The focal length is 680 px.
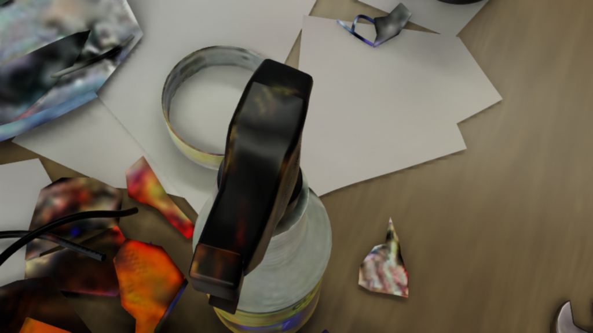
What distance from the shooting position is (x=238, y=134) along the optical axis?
21.3 centimetres

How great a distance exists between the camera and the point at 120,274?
408 millimetres

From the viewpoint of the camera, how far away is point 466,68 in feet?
1.672

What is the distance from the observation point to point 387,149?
0.481 metres

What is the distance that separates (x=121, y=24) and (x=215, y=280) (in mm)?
333

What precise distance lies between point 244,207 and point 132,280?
0.226 metres

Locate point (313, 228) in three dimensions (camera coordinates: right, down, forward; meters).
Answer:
(0.008, 0.029, 0.313)

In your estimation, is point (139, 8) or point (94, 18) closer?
point (94, 18)

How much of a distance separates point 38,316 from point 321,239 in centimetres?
19.5

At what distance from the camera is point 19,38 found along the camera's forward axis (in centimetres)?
47.0

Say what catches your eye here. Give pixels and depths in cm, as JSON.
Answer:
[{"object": "red wrapper", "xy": [139, 185], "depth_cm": 45.5}, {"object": "white paper", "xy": [109, 148], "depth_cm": 46.8}, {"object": "white sheet", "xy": [368, 137], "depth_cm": 48.3}]

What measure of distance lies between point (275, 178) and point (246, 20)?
0.327 m

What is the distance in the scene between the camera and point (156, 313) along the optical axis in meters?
0.392

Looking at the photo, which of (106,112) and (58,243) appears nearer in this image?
(58,243)

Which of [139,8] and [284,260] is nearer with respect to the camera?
[284,260]

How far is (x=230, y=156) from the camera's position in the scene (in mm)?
209

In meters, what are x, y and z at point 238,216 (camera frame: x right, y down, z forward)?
(-0.017, 0.015, 0.201)

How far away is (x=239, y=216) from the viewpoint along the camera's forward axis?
0.201 metres
